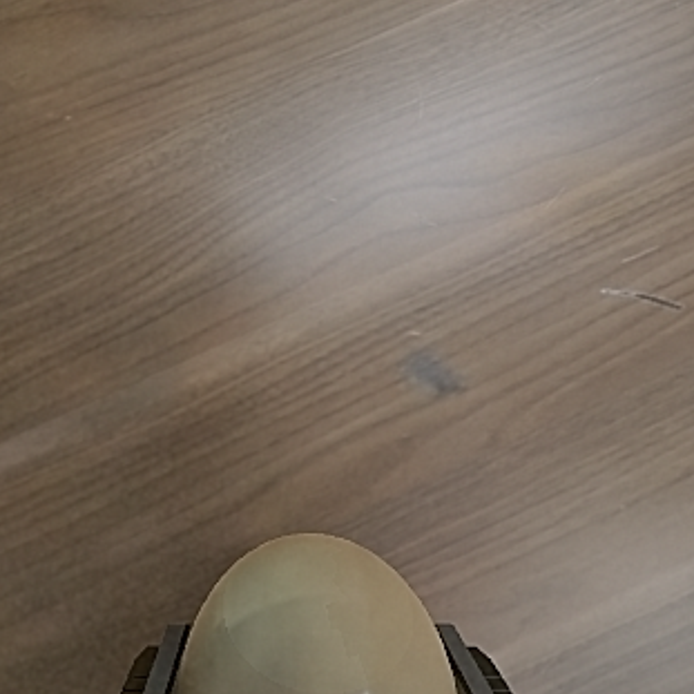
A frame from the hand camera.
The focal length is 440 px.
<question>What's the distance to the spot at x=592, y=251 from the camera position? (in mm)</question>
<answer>Its depth is about 224 mm.</answer>
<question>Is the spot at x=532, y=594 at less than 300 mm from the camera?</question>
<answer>yes</answer>
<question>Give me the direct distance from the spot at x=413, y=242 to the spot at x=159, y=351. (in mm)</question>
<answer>~129 mm</answer>
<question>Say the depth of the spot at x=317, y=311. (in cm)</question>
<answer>Maybe 20.3 cm.</answer>
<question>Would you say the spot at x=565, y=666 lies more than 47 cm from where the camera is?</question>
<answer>no</answer>
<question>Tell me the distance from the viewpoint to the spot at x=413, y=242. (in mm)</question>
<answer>Looks like 208 mm.</answer>
